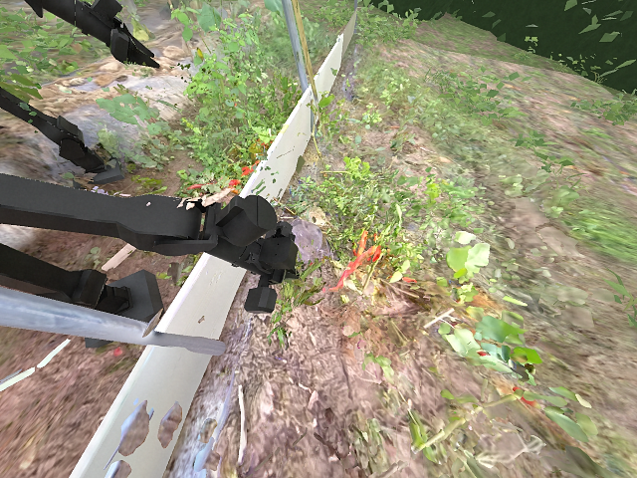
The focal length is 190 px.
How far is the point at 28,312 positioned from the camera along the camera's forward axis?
0.19m

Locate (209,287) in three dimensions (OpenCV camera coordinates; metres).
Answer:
(-0.232, 0.103, 0.397)

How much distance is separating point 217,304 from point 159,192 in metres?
0.59

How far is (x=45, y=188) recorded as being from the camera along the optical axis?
7.58 inches

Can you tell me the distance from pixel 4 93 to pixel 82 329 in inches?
30.45

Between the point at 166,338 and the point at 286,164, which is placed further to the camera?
the point at 286,164

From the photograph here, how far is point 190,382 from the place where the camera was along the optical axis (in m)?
0.40

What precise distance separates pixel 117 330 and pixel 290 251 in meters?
0.26

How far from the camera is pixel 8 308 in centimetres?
17.7

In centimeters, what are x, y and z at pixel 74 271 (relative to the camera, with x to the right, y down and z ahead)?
(-46.3, 6.1, 35.3)

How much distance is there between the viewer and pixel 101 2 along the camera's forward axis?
45.7 cm

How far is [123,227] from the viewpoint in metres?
0.21

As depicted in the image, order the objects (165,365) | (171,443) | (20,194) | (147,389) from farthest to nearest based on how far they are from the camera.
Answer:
(171,443) > (165,365) > (147,389) > (20,194)

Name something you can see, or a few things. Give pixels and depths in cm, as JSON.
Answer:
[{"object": "grey post", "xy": [55, 318], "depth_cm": 20.5}, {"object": "wooden stake", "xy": [304, 47], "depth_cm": 69.6}]

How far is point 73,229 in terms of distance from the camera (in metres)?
0.21

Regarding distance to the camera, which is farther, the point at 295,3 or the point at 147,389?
the point at 295,3

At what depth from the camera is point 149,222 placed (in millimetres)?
225

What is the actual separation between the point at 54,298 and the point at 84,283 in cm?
3.9
